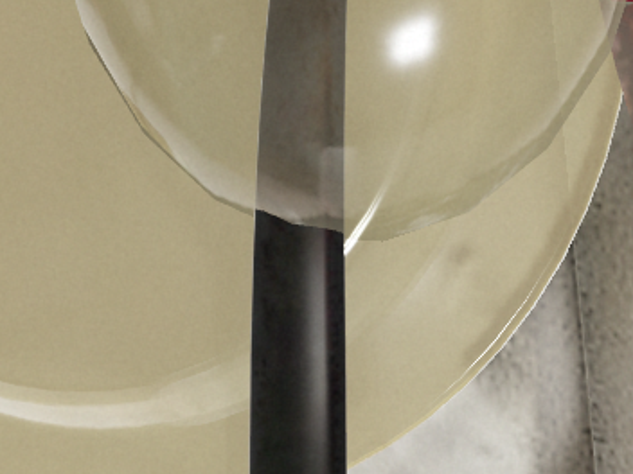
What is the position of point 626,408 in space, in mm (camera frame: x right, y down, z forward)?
(72, 40, 148)

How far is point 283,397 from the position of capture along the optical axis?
0.119 meters

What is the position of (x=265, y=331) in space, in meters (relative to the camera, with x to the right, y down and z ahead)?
(-0.010, 0.018, 0.117)

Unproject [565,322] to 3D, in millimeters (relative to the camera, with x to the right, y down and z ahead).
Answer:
(58, 20, 149)

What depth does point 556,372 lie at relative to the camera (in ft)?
0.494

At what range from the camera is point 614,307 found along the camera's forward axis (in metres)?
0.146

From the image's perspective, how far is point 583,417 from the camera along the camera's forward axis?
151 millimetres

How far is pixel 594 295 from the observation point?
14.7 centimetres

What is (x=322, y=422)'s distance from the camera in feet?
0.392

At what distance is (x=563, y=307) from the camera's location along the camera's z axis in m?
0.148

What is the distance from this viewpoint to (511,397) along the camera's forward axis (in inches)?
6.03

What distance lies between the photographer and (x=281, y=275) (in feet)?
0.378
